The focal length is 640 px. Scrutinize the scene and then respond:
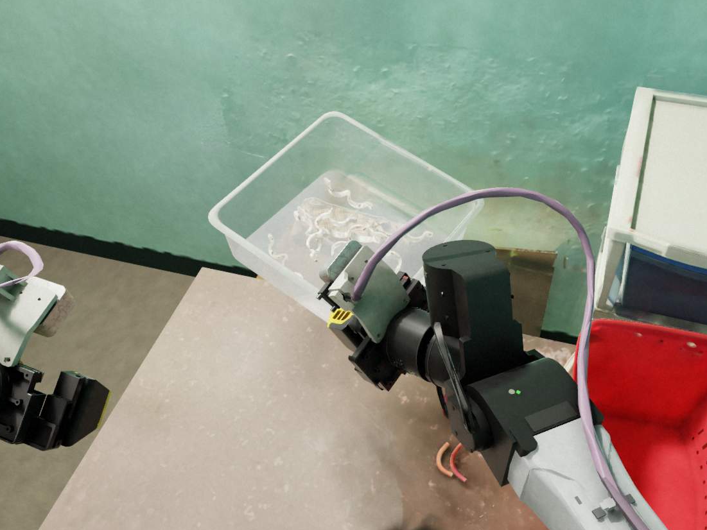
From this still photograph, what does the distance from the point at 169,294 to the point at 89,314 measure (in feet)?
0.822

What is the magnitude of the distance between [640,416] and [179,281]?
1554 mm

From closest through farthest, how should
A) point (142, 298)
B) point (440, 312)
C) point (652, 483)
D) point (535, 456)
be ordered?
point (535, 456) → point (440, 312) → point (652, 483) → point (142, 298)

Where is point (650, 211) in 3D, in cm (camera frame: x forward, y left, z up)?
(90.4, -42.7, 7.7)

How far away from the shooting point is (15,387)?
535 mm

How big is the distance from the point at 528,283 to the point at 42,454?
1.310m

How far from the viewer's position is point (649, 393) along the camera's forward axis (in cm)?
88.3

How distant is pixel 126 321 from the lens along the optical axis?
1990 millimetres

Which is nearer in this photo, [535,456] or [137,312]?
[535,456]

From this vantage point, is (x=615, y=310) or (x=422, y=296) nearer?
(x=422, y=296)

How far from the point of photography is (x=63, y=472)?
5.354 feet

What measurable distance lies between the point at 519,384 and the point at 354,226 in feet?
1.313

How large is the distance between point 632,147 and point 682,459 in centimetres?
47.6

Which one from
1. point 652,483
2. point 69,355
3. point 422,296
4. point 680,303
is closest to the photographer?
point 422,296

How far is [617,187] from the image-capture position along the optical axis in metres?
0.932

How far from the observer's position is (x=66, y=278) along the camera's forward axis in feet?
7.042

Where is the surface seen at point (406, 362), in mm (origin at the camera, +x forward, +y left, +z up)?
(545, -46, -83)

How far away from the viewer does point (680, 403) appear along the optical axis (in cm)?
88.2

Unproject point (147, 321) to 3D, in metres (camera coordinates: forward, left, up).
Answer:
(1.984, 0.638, -0.174)

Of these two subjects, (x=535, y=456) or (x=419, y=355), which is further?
(x=419, y=355)

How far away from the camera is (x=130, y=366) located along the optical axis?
1.861m

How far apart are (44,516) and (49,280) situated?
2.811 feet

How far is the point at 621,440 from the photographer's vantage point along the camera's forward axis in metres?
0.893
